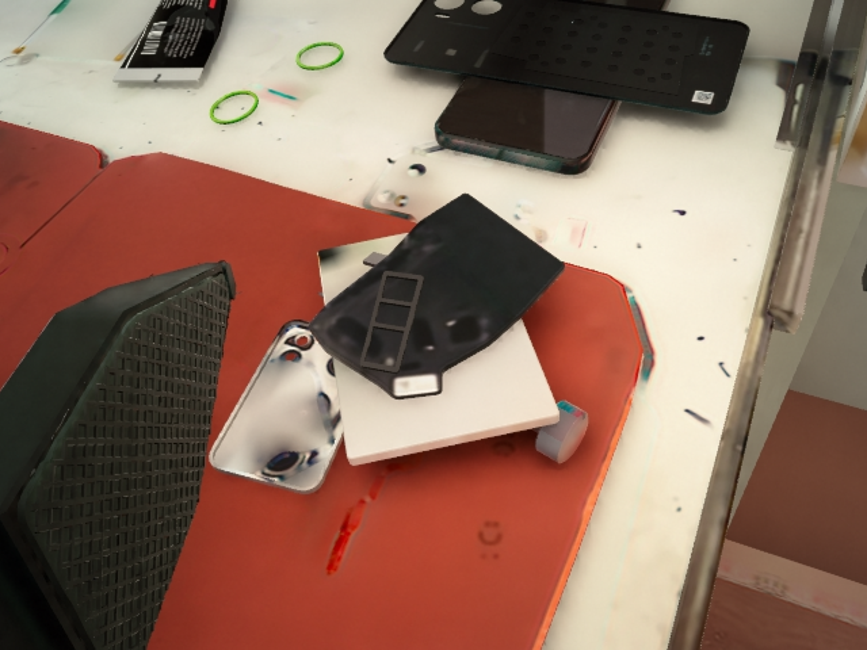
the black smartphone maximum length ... 7.3 centimeters
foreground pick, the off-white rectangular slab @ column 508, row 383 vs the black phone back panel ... the off-white rectangular slab
